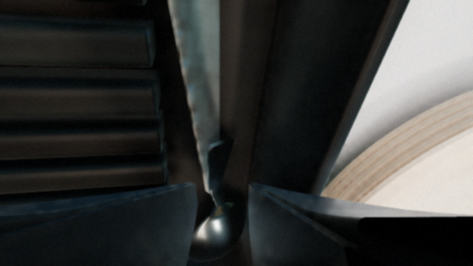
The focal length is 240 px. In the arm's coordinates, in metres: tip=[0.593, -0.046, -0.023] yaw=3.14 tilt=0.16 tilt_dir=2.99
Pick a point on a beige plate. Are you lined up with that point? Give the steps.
Beige plate: at (358, 159)
Going straight down, the gripper lands at: (219, 173)
Error right in the picture ≈ 0.069 m
Error up in the picture ≈ -0.010 m, ignoring height (the point only appears above the landing spot because of the viewpoint)
Picture right, in the arm's axes = (cos(yaw), sin(yaw)) = (cos(3.14), sin(3.14)) = (-1.000, 0.002)
Picture up, in the arm's axes = (-sin(yaw), cos(yaw)) = (-0.002, -1.000)
Move = error right × picture right + error up × picture up = 0.069 × (-1.000, 0.002) + (-0.010) × (-0.002, -1.000) = (-0.069, 0.010) m
New position = tip + move = (0.593, -0.046) + (-0.069, 0.010) = (0.524, -0.036) m
Length of the move = √((-0.069)² + 0.010²) = 0.070 m
Lined up (within 0.02 m)? 0.070 ≥ 0.02, so no
